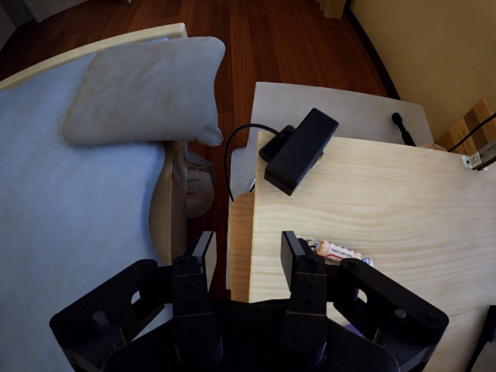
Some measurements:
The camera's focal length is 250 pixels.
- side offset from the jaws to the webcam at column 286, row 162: right by 2.9 cm
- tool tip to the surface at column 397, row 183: 18.6 cm
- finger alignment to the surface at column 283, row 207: right by 3.3 cm, then up by 0.4 cm
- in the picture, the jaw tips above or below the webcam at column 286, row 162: below
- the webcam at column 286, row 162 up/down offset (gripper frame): up by 4.8 cm
